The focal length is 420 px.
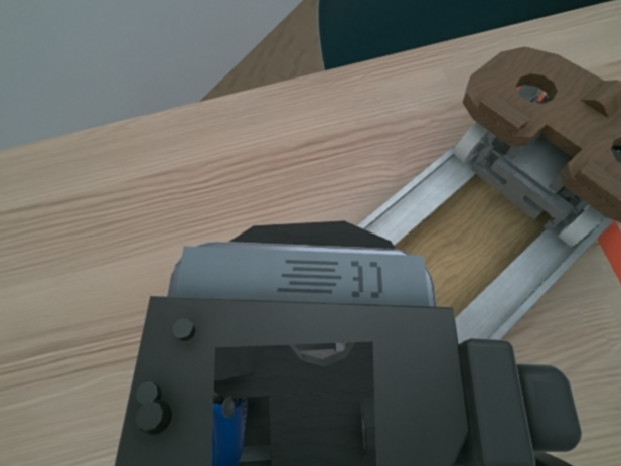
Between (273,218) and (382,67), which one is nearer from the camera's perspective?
(273,218)

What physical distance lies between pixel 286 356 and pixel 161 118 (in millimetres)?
326

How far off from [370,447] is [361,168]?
10.05 inches

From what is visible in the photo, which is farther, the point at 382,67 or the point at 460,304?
the point at 382,67

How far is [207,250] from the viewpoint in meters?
0.067

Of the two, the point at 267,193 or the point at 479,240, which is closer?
the point at 479,240

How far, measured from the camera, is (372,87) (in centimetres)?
39.0

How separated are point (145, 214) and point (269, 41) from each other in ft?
4.092

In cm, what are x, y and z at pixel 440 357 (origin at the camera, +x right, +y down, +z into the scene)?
(1.7, 1.7, 5.5)

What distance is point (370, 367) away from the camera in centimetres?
14.4

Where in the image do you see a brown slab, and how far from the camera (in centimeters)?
(572, 150), 26.1 centimeters

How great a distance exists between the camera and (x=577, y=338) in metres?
0.293

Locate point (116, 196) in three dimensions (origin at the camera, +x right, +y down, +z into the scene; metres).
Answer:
(-0.173, -0.032, 0.370)

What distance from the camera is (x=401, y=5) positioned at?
0.448 meters

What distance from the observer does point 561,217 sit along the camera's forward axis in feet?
0.892

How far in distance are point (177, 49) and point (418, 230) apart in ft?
3.584

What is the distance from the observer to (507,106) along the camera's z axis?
0.878ft

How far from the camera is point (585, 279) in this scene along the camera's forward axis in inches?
12.10
